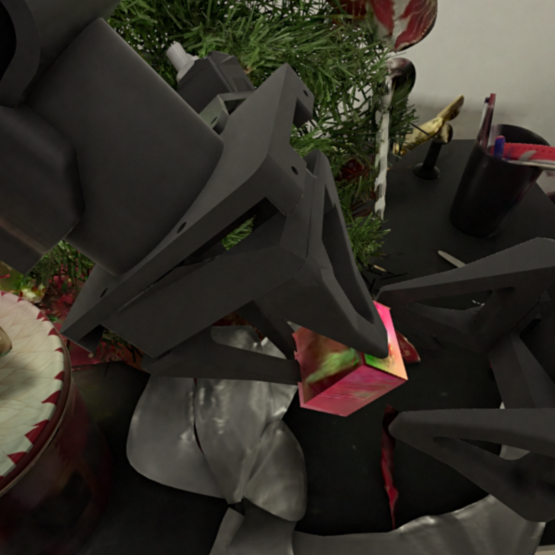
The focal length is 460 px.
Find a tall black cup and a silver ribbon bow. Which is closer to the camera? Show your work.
Tall black cup: pixel (496, 163), depth: about 52.7 cm
Silver ribbon bow: pixel (260, 479), depth: about 37.3 cm
Depths: 37.3 < 52.7
Closer to the camera: silver ribbon bow
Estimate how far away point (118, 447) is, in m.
0.416
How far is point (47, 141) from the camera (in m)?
0.106
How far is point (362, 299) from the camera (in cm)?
17.8
